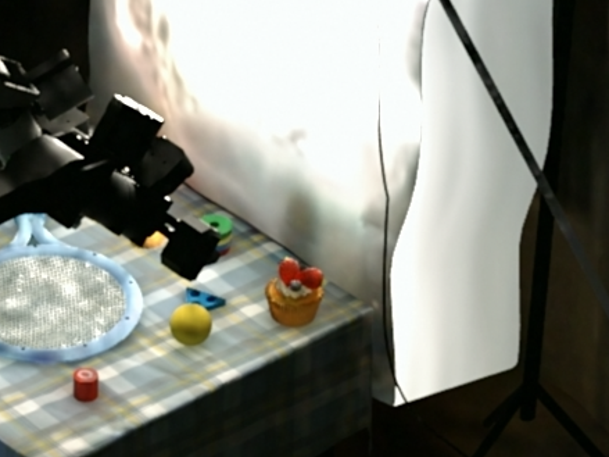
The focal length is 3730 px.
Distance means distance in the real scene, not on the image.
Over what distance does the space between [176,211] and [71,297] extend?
24.1 cm

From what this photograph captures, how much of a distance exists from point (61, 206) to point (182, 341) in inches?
20.50

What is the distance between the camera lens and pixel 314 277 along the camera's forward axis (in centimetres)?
438.0

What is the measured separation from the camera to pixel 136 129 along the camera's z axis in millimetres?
3900

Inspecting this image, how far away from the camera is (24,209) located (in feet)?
12.601

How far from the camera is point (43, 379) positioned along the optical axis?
4.296 metres

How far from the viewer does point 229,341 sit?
437.5 cm

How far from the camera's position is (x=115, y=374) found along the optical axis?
14.145ft

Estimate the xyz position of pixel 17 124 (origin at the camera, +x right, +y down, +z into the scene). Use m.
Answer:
(-0.331, -0.120, 4.300)

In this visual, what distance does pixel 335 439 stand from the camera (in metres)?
4.501

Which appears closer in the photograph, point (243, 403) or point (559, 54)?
point (243, 403)

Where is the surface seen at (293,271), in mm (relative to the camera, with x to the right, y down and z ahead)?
(-13, 51, 4387)

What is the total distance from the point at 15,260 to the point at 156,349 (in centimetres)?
23.8

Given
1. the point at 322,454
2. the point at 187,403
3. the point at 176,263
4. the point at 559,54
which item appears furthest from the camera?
the point at 559,54

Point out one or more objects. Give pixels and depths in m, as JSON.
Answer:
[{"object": "yellow ball", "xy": [186, 327], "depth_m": 4.335}, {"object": "cupcake", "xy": [304, 297], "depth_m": 4.386}, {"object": "blue racket", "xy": [100, 261], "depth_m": 4.472}]

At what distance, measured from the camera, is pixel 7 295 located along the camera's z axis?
443.4 centimetres

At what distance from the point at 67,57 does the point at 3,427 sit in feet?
1.429

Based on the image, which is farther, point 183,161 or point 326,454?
point 326,454
